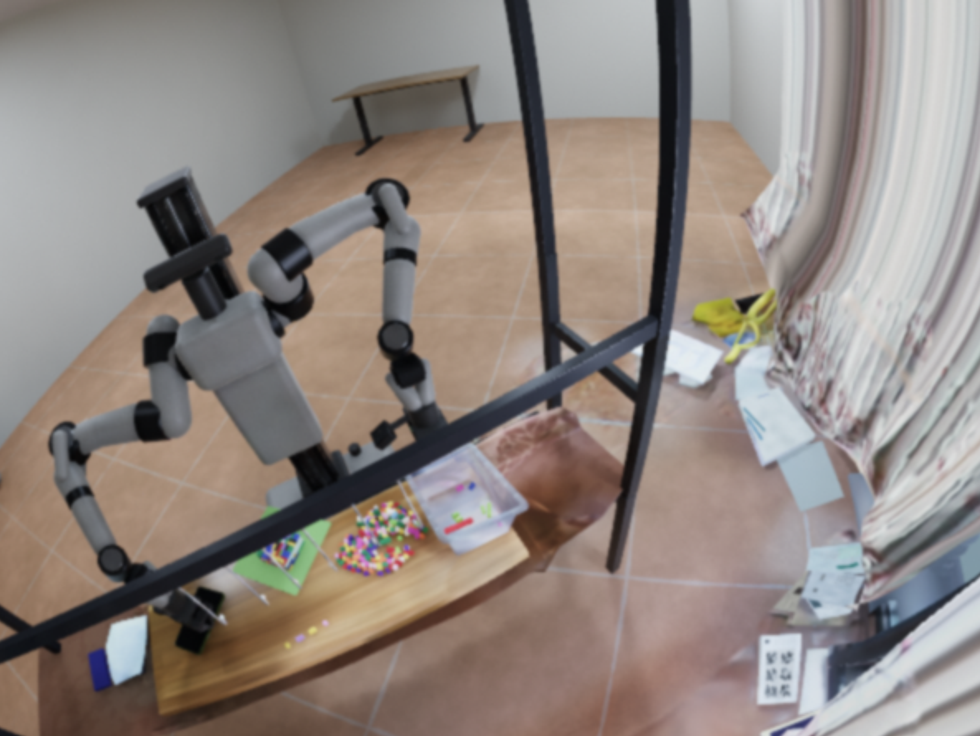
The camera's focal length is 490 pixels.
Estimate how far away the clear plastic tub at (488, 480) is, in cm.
96.9
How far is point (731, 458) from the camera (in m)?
1.457
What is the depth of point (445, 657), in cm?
120.6
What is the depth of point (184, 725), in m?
0.755
